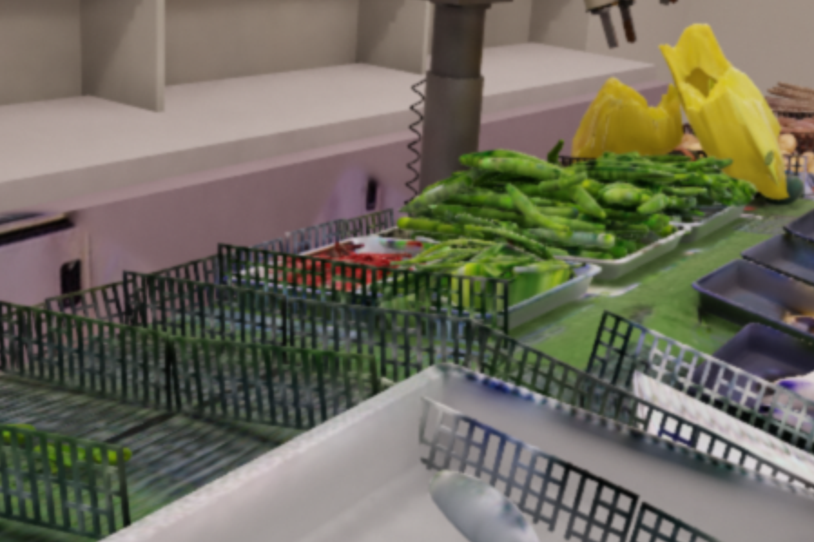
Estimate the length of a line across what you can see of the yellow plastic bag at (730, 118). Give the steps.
True size ≈ 50.1 cm
Edge pixels: (681, 36), (778, 199)
Apparent size = √((778 - 681)² + (199 - 36)²) = 190 px
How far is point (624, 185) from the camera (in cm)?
252.7
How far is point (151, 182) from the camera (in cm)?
325.3
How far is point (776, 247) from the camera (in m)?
2.548
